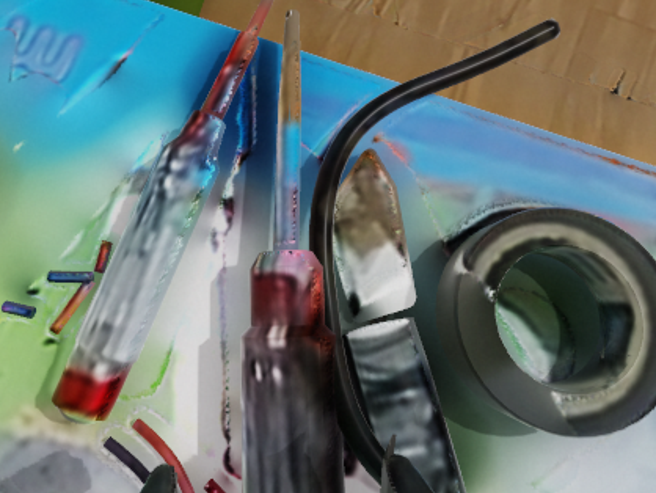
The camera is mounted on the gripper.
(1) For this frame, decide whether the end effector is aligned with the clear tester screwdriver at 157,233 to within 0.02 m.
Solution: No.
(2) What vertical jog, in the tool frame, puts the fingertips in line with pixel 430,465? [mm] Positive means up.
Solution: -15
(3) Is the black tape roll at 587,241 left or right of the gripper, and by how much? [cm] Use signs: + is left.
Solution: -7.7
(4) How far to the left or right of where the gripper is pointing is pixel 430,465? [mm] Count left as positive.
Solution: -33
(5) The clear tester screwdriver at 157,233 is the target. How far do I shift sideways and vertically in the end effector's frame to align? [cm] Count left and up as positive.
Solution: 3.0, 2.3
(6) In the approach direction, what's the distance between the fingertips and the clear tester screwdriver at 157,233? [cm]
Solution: 5.1
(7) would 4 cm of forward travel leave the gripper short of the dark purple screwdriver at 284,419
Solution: No.
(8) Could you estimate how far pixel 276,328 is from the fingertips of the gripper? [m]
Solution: 0.034
